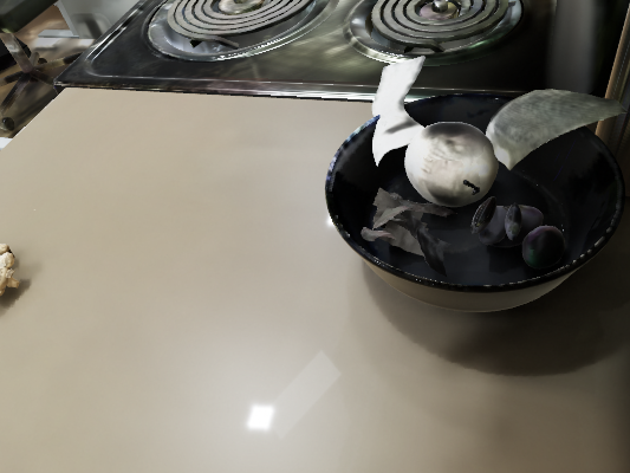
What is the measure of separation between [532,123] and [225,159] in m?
0.26

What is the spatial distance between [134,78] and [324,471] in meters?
0.47

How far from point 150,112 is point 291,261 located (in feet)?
0.86

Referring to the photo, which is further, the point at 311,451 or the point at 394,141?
the point at 394,141

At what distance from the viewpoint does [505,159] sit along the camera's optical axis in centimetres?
34.4

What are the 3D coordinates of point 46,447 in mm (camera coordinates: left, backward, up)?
(157, -316, -123)

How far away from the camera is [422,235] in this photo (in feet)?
1.06

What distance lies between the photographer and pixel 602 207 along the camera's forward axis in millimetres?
315

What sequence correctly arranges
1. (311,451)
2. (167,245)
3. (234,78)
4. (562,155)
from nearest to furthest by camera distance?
(311,451) → (562,155) → (167,245) → (234,78)

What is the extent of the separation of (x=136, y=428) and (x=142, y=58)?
460 millimetres

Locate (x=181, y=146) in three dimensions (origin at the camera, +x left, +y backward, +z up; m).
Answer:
(0.123, -0.495, 0.083)

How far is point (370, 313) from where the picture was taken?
337mm

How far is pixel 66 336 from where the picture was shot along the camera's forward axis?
1.209 ft

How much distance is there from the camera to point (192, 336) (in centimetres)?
35.0

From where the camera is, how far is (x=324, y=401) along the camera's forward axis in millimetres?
304

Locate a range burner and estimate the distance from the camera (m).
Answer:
[436, 24], 0.542 m

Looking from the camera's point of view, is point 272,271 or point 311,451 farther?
point 272,271

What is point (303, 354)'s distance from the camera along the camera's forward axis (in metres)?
0.33
